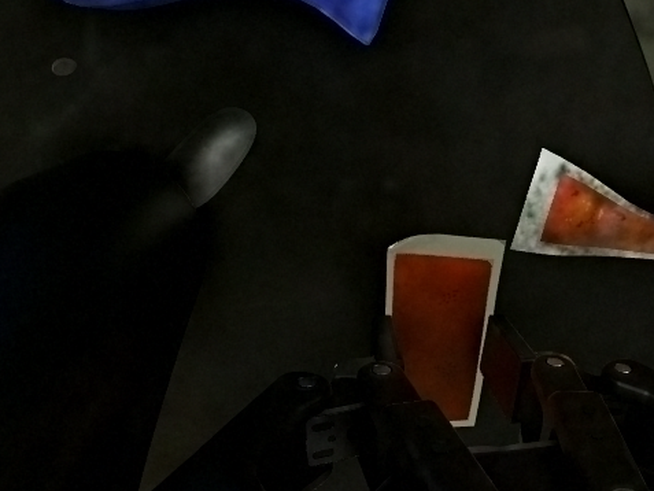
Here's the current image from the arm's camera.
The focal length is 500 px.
Operator: So how far is the point at (104, 214) from the point at (252, 414) in centimetres? Round it. Tell me briefly.
Robot: Approximately 6 cm.
Operator: How far does the camera sit from the point at (200, 332) in centimetres? Round it. Tell me briefly.
Robot: The depth is 18 cm.
Operator: Need to know how much deeper the point at (503, 231) is than the point at (104, 214). Use centimetres. Round it. Tell me briefly.
Robot: Just about 6 cm.
Operator: Which is farther from the spot the photo was taken from, the point at (428, 107) or the point at (13, 288)? Tell me briefly.
Robot: The point at (428, 107), it's more distant.
Operator: what is distance of the point at (252, 414) to the camera
Use centimetres. Round it. Tell me briefly.
Robot: Looks like 10 cm.
Operator: From where this photo was taken, how far away is the point at (121, 139) in centimetres? Round it. Tell me briefly.
Robot: 16 cm.
Operator: Between the point at (428, 107) and the point at (13, 288), what's the distance in centimetres? Round it. Tell me briefly.
Robot: About 13 cm.
